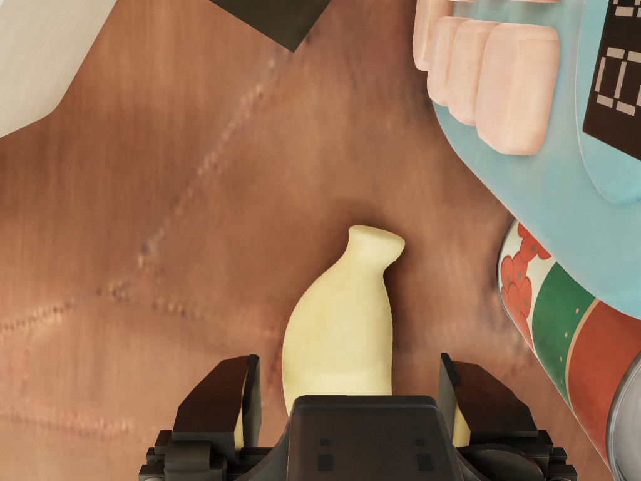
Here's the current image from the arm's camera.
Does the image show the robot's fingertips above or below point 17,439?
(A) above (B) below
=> A
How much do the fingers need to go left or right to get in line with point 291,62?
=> 1.7 centimetres left
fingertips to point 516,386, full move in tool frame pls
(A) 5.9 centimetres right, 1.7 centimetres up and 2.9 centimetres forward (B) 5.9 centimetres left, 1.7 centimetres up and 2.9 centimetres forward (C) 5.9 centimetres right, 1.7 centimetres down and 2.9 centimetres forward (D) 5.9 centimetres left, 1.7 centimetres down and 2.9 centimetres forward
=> C
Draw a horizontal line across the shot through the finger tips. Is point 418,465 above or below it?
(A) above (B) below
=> B
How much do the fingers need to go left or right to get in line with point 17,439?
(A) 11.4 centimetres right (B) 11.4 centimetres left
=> B
